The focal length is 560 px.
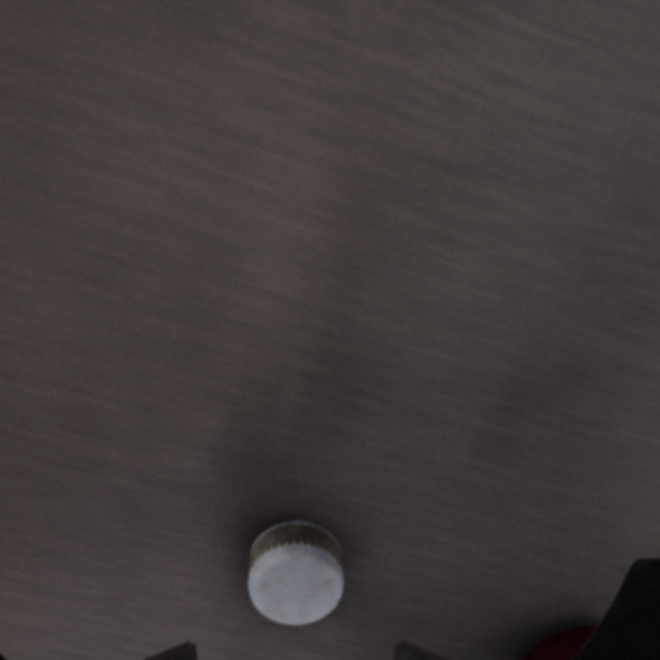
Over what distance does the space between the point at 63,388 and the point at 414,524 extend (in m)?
0.116

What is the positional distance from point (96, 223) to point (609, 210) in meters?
0.132

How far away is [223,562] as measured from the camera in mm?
178

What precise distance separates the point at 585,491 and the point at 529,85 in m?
0.121

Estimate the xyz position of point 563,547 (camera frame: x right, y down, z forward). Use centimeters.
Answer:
(7.8, 7.4, 18.4)

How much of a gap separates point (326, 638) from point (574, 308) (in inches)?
5.50

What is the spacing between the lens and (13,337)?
15.0cm

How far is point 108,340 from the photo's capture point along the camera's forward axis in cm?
15.2

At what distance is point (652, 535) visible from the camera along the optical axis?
0.606ft

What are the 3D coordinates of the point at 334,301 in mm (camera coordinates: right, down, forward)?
(1, -7, 152)

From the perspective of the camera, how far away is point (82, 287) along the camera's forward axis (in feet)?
0.481

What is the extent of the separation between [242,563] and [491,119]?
15.1 centimetres

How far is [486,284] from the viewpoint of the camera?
153mm

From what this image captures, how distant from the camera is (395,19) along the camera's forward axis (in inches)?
5.20

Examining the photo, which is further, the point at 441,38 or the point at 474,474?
the point at 474,474

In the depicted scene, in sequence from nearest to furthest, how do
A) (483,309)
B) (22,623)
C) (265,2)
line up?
(265,2), (483,309), (22,623)

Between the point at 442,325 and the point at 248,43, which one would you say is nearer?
the point at 248,43

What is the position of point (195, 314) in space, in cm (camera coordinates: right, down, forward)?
(-3.7, -0.4, 15.1)

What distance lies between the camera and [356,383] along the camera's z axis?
0.160 m

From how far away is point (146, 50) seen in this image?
131 mm

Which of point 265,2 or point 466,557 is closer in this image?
point 265,2

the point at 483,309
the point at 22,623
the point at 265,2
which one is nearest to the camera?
the point at 265,2

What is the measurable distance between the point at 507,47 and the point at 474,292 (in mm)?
58
